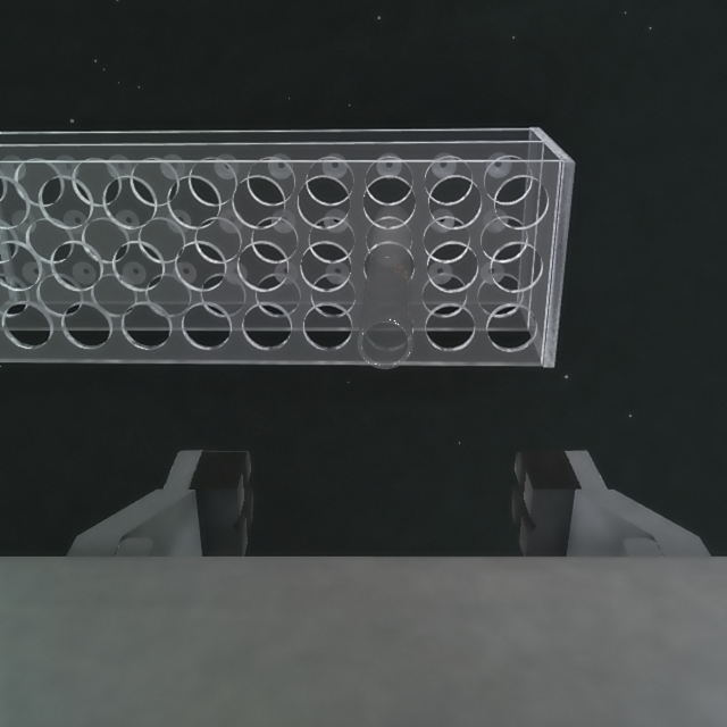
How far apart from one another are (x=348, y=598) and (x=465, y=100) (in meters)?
0.277

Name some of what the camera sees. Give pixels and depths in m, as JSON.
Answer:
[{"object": "clear test tube rack", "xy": [201, 235], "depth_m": 0.297}]

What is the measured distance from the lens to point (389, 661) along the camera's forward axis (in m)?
0.101

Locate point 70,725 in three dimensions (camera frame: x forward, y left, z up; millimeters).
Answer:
(93, 34, -42)

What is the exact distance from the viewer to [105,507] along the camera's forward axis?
0.441 m

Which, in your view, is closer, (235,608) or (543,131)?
(235,608)

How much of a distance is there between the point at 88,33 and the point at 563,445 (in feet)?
0.977

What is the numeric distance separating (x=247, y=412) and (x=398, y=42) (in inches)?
7.64

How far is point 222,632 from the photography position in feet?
0.347

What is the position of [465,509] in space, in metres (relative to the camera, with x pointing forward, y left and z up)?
(0.434, -0.056, -0.080)

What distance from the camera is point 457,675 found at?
9.9cm

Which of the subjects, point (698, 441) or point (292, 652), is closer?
point (292, 652)

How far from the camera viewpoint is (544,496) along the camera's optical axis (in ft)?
0.506

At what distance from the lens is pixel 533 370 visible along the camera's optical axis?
0.396 metres

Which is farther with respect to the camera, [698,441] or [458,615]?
[698,441]

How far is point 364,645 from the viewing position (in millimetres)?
104

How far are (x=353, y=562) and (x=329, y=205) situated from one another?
0.228 metres

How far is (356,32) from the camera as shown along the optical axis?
33.2cm
